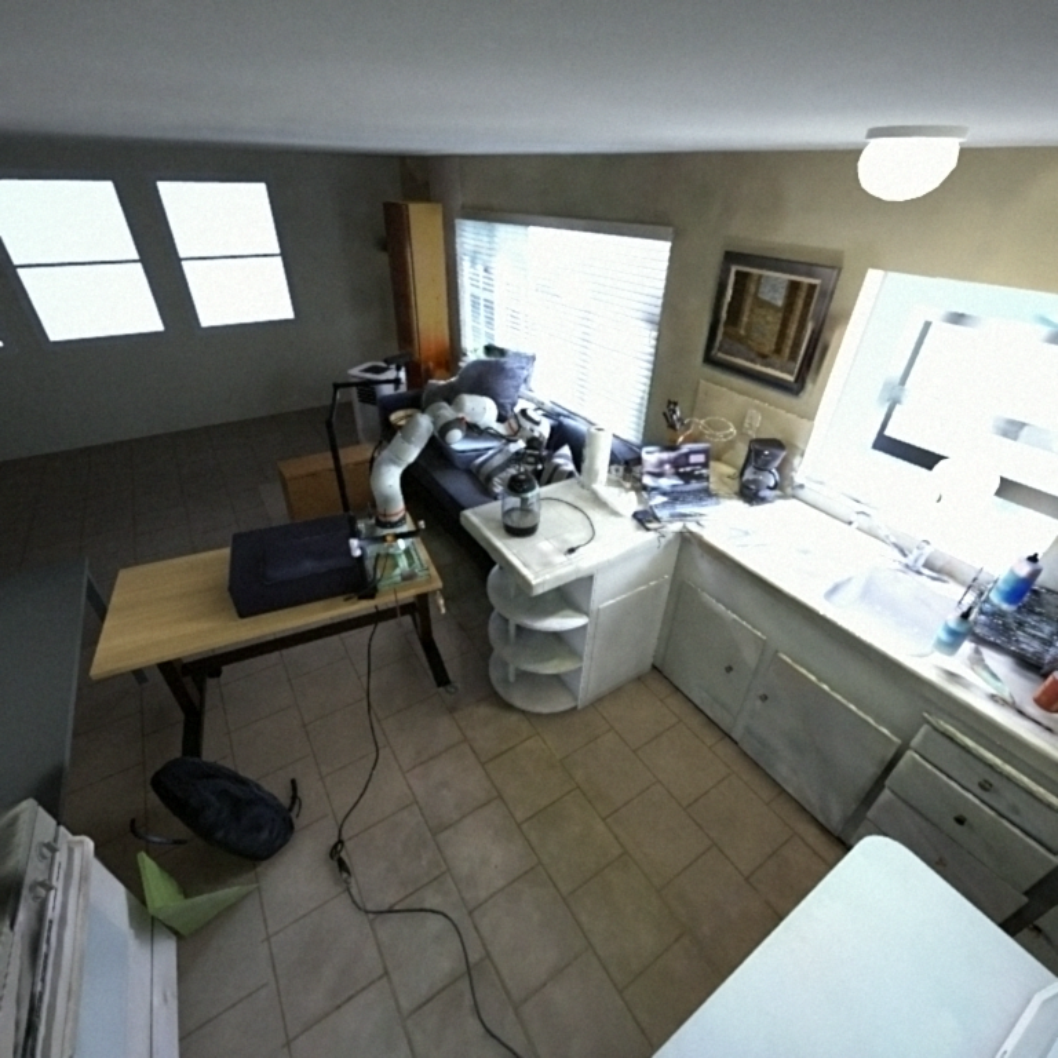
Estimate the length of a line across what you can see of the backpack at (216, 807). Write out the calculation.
Physical size ≈ 50.3 cm
Edges: (157, 795), (294, 824)
Apparent size = √((294 − 157)² + (824 − 795)²) = 140 px
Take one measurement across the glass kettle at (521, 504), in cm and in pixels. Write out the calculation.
Physical size ≈ 25.0 cm
Edges: (521, 471), (521, 534)
Apparent size = 534 − 471 = 63 px
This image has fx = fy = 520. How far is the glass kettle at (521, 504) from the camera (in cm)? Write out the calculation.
Distance from the camera = focal length × physical size / apparent size = 520 × 25.0 / 63 = 206.3 cm
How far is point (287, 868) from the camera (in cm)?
194.0
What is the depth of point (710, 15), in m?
0.380
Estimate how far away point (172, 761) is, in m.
1.824
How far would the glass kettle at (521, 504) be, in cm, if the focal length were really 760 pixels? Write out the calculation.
Distance from the camera = focal length × physical size / apparent size = 760 × 25.0 / 63 = 301.6 cm
